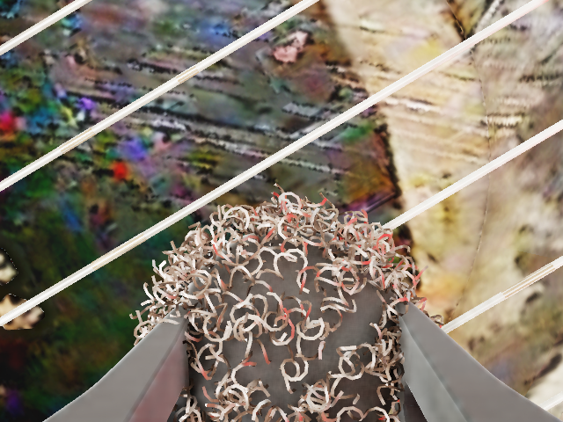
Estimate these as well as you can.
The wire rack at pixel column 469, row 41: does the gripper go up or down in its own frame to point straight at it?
Up.

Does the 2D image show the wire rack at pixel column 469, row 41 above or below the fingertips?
Above.

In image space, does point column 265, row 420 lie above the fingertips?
No.

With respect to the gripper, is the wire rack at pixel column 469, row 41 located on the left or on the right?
Right.

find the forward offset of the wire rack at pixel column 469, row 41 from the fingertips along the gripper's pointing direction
39 mm.

